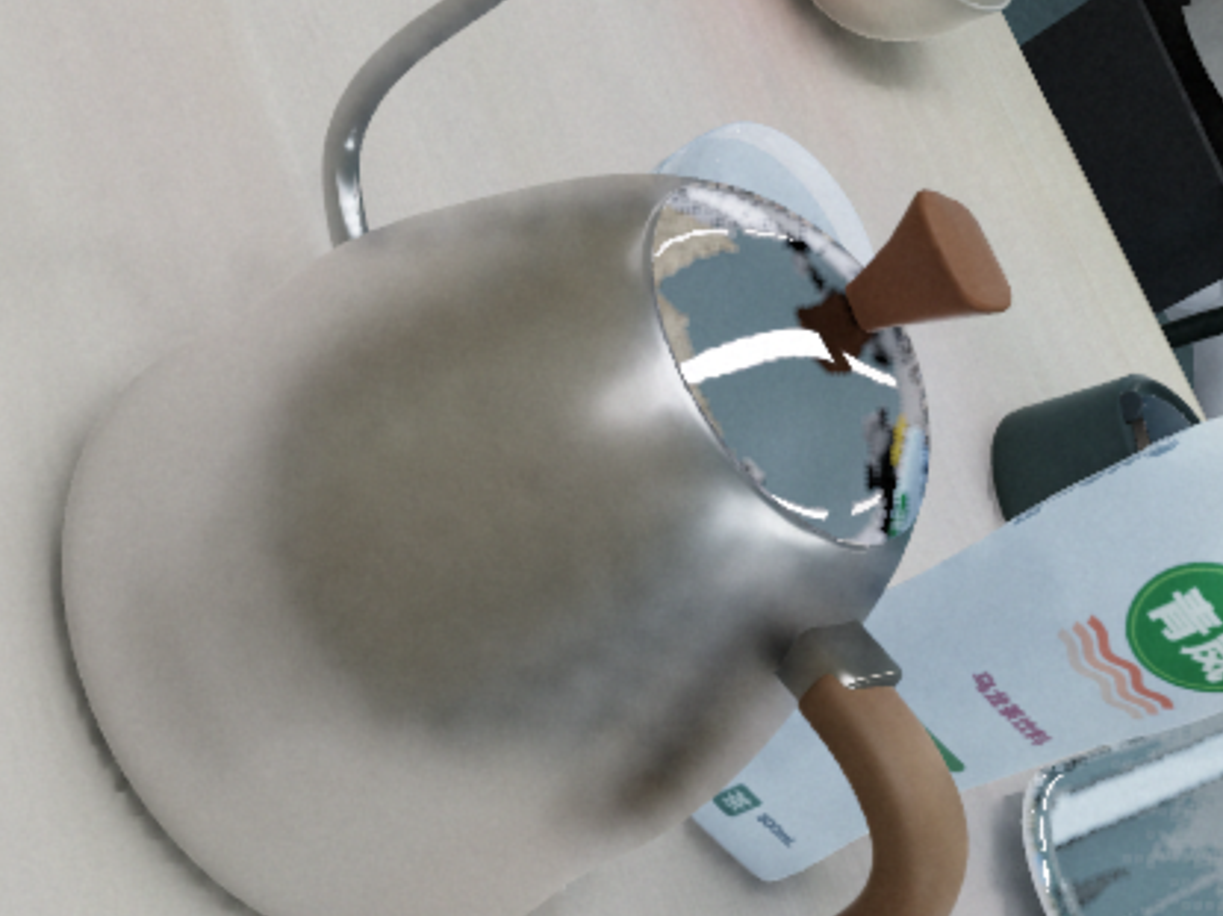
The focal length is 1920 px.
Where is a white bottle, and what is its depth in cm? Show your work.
Location: (991, 643)
Edge pixels: (1086, 477), (1206, 718)
Span in the image = sqrt((1206 - 1086)^2 + (718 - 477)^2) = 269 px
True span ≈ 6.0 cm
Depth = focal length * true span / span in the image = 1920 * 6.0 / 269 = 42.8 cm
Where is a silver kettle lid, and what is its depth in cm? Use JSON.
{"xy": [835, 366], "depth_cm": 34.8}
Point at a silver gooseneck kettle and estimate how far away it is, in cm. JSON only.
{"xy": [284, 531], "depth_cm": 36.6}
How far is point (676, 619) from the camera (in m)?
0.348
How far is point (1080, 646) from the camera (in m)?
0.432
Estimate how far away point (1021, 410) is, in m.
0.735
